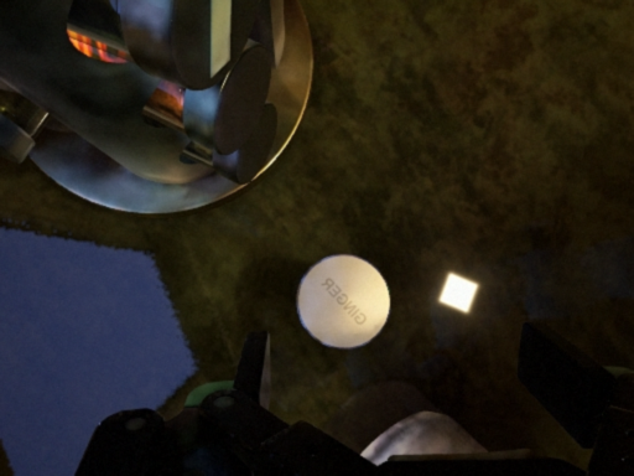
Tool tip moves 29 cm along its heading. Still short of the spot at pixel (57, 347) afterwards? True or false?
false

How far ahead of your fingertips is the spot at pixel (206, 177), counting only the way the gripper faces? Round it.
approximately 13 cm

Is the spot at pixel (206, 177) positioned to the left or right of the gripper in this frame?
left

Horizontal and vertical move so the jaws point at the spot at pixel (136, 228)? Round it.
left 13 cm and up 1 cm

